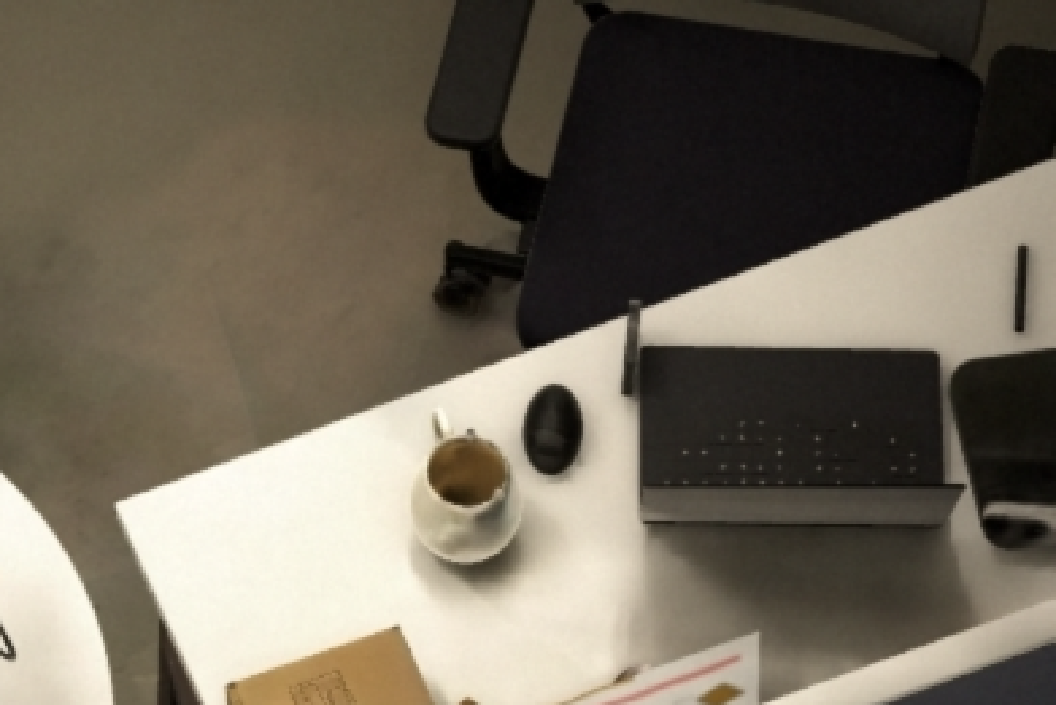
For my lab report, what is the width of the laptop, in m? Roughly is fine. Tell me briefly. That'd be about 0.3 metres.
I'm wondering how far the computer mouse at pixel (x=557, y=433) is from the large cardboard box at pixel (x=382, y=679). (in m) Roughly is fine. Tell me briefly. Around 0.4 metres.
